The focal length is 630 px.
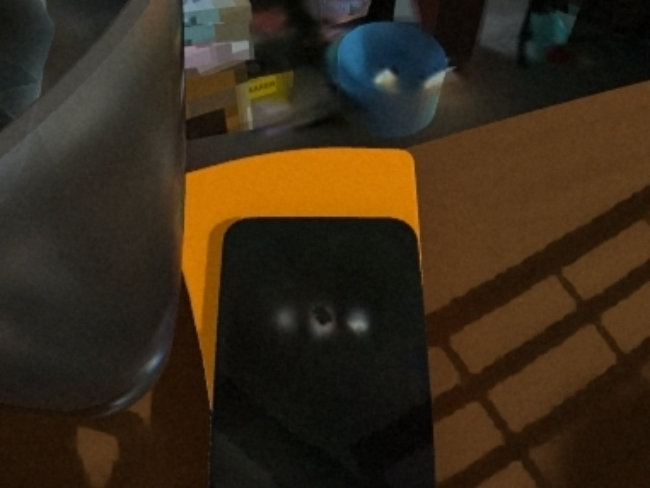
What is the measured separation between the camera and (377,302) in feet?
0.690

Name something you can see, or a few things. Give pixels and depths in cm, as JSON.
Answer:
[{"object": "black phone", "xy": [352, 485], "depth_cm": 17.9}, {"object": "blue bucket", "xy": [384, 67], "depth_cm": 114.0}]

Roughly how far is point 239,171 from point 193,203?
0.023 m

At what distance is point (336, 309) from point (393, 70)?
3.271 ft

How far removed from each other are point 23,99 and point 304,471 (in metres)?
0.140

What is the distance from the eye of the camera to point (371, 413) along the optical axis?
0.190 metres

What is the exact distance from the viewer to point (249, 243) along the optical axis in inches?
8.71

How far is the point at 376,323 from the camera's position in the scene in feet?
0.677

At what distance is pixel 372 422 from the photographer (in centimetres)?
18.9

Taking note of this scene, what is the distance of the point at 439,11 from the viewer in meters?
1.133

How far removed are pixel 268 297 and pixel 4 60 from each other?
0.150 m

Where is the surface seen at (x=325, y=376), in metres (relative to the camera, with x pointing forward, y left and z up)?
(0.197, 0.000, -0.042)

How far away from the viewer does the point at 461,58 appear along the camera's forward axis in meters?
1.310

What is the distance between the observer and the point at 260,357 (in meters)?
0.199

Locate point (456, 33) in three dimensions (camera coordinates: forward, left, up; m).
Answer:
(1.224, -0.270, 0.436)
